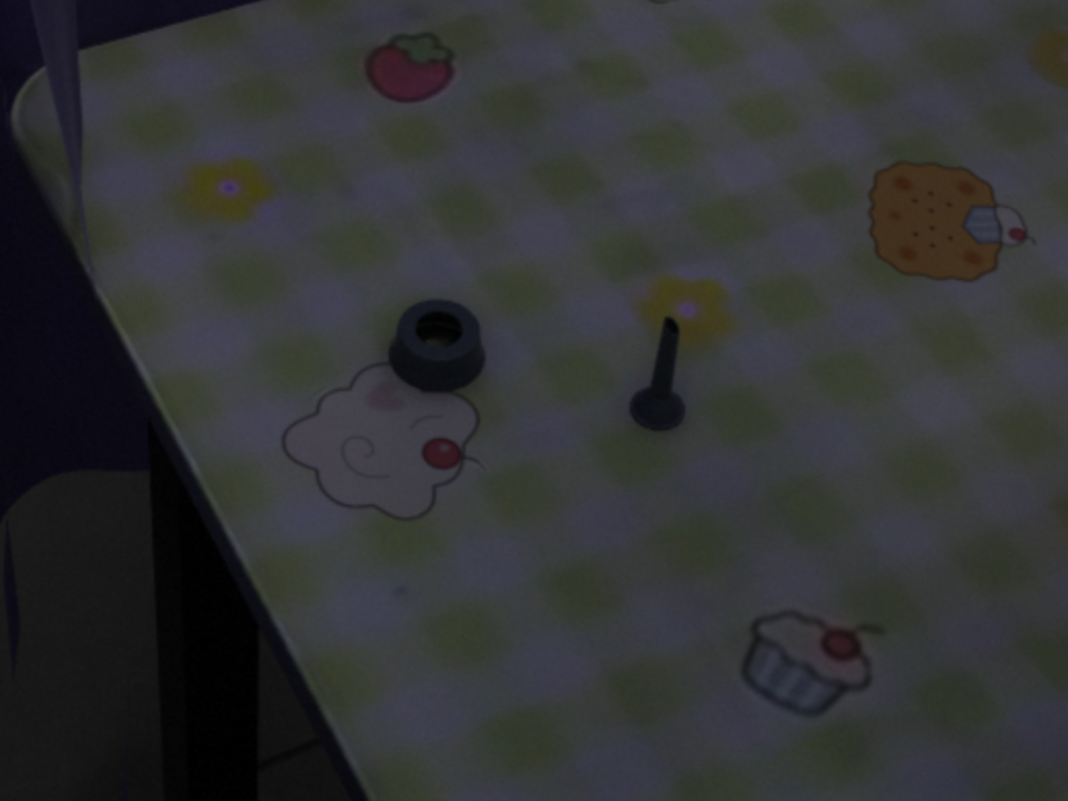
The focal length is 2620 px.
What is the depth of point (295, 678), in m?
0.888
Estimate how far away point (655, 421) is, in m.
0.957
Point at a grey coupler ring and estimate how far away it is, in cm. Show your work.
Position in the image: (408, 355)
Endpoints: (437, 298), (437, 391)
Apparent span = 391 − 298 = 93 px
True span ≈ 3.6 cm
Distance from the camera = focal length × true span / apparent span = 2620 × 3.6 / 93 = 101.4 cm
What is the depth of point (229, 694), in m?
1.318
